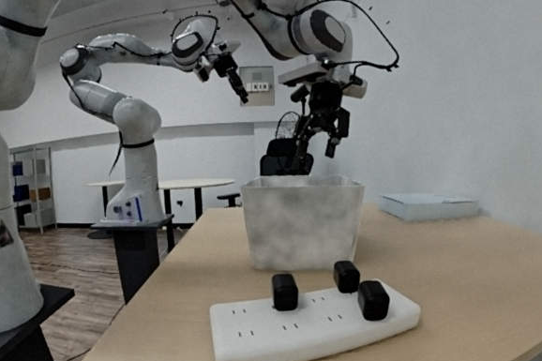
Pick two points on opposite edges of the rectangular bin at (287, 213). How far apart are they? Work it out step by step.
Actual span ≈ 19.9 cm
Edge pixels: (244, 223), (360, 223)
Span in pixels = 360 - 244 = 116 px
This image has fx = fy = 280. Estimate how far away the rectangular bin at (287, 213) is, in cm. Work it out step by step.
Depth = focal length × actual span / span in pixels = 280 × 19.9 / 116 = 48.0 cm
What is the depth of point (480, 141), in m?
0.743
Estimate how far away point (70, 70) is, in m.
0.719
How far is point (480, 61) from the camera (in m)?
0.660
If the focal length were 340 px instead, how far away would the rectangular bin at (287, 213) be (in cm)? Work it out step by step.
Depth = focal length × actual span / span in pixels = 340 × 19.9 / 116 = 58.3 cm
